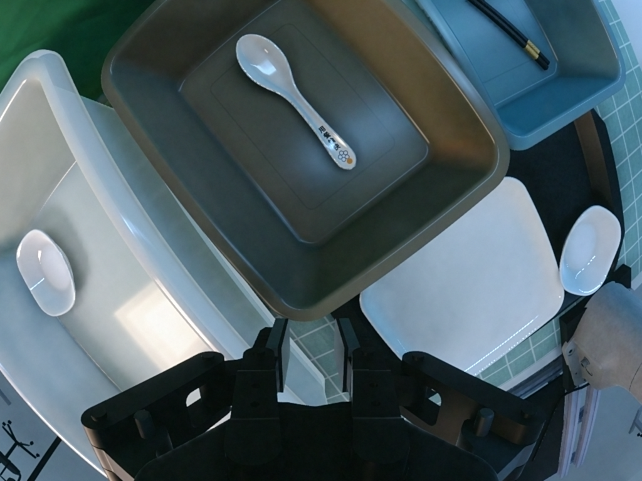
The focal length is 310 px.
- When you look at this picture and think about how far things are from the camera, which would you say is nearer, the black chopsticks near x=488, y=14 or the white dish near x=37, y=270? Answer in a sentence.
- Checking the black chopsticks near x=488, y=14 against the white dish near x=37, y=270, the one with less depth is the black chopsticks.
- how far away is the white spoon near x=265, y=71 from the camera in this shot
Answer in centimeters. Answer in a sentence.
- The white spoon near x=265, y=71 is at a depth of 26.7 cm.
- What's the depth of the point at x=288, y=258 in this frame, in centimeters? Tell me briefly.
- The point at x=288, y=258 sits 27.4 cm from the camera.
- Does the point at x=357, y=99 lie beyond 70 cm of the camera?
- No
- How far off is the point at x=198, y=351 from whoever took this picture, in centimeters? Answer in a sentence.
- From where the picture was taken, the point at x=198, y=351 is about 37.5 cm away.
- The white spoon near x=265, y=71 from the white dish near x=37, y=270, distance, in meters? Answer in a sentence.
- The white dish near x=37, y=270 lies at a distance from the white spoon near x=265, y=71 of about 0.442 m.
